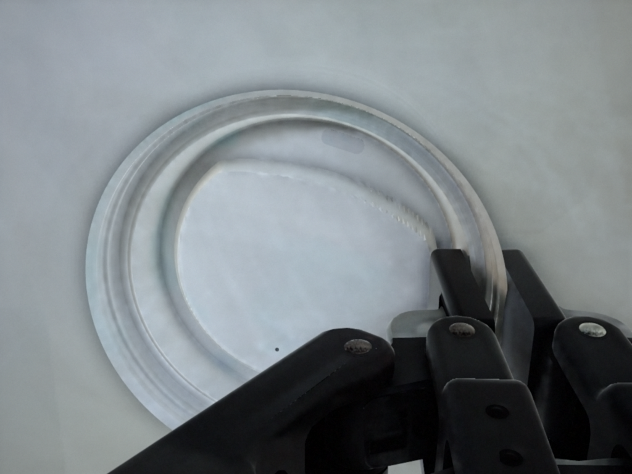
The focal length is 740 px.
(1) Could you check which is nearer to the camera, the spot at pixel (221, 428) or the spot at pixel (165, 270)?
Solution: The spot at pixel (221, 428).
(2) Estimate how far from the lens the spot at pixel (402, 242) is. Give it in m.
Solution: 0.171 metres.
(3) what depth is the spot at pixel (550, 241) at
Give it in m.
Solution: 0.183 metres.
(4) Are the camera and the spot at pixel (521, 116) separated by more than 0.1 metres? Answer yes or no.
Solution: Yes.
